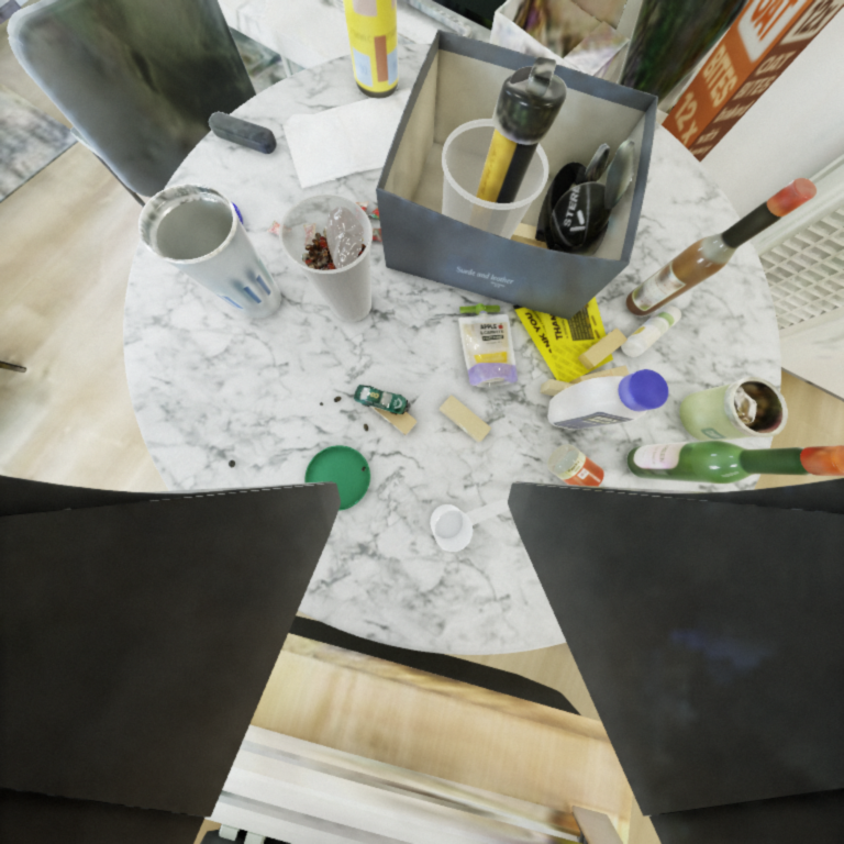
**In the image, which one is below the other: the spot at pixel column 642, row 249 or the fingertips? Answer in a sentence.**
In the image, the fingertips are below the spot at pixel column 642, row 249.

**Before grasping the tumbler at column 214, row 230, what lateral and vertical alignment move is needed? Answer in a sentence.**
Centering the claw on the tumbler means moving it 0.258 metres to the left and 0.122 metres up.

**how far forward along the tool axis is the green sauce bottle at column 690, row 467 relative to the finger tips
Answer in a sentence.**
In the gripper's forward direction, the gap from the tips to the green sauce bottle at column 690, row 467 measures 0.146 metres.

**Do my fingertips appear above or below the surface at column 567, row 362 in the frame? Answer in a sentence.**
The fingertips appear below the surface at column 567, row 362 in the frame.

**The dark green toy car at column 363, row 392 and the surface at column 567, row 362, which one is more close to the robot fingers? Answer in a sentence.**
Between the dark green toy car at column 363, row 392 and the surface at column 567, row 362, the end effector is closest to the dark green toy car at column 363, row 392.

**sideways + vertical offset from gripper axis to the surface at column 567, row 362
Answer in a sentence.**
Aligning the claw with the surface at column 567, row 362 in the gripper's own frame takes 0.224 metres to the right and 0.042 metres down.

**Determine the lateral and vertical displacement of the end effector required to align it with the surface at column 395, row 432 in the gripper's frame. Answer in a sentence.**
Aligning the claw with the surface at column 395, row 432 in gripper coordinates takes 0.040 metres to the left and 0.120 metres down.

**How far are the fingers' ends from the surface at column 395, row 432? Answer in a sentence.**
From the fingertips, the distance to the surface at column 395, row 432 comes to 0.262 metres.

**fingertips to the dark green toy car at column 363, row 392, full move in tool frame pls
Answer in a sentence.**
Using the gripper's own axes, the move from the fingertips to the dark green toy car at column 363, row 392 is 0.080 metres to the left, 0.062 metres down and 0.237 metres forward.

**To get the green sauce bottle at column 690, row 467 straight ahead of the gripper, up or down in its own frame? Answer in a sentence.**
To aim directly at the green sauce bottle at column 690, row 467, the end effector must shift, in its own frame, down.

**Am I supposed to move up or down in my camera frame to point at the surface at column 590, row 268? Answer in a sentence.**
In this camera frame, the fingers aim at the surface at column 590, row 268 once they move up.

